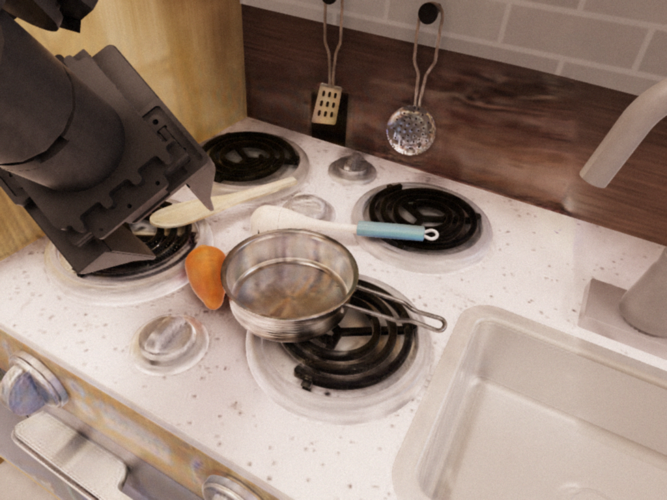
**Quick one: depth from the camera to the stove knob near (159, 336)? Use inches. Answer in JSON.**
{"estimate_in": 13.1}

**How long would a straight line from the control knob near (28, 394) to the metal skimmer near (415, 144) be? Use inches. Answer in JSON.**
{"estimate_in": 16.5}

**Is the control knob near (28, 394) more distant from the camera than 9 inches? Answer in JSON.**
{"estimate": true}

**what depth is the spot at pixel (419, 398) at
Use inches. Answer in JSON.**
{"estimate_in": 13.1}

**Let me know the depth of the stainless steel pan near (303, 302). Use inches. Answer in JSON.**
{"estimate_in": 14.4}

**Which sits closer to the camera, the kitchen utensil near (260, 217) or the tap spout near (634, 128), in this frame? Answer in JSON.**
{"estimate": "tap spout"}

